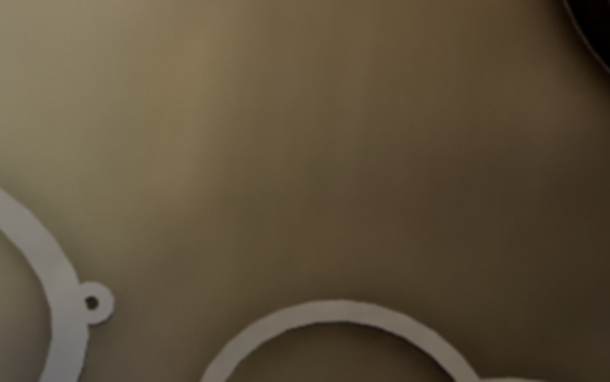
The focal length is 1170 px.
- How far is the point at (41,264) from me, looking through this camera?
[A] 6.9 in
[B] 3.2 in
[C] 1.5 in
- A
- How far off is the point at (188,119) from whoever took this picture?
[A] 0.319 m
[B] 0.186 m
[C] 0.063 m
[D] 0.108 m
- B
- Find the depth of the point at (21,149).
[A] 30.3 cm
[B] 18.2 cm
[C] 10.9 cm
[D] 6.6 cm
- B
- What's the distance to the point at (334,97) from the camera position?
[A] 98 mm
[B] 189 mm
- B
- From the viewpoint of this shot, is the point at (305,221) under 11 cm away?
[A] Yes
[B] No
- B
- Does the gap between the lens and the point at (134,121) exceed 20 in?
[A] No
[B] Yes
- A
